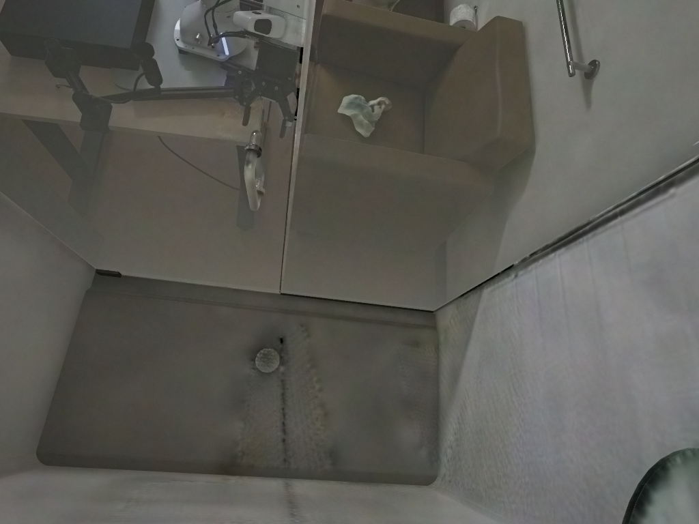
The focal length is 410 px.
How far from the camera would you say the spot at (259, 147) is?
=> 0.813 meters
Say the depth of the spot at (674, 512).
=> 0.635 meters
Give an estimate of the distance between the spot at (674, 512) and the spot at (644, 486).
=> 0.057 meters
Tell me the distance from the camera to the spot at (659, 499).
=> 0.637 meters
